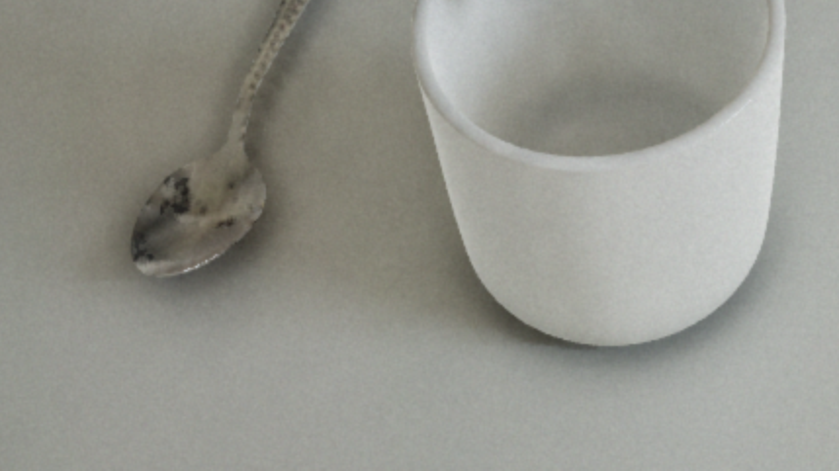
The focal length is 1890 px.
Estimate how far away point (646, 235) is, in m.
0.432
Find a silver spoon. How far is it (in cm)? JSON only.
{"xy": [196, 215], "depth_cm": 51.2}
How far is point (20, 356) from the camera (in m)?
0.493
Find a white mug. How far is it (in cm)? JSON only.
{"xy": [534, 104], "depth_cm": 51.0}
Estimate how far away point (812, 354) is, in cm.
47.7
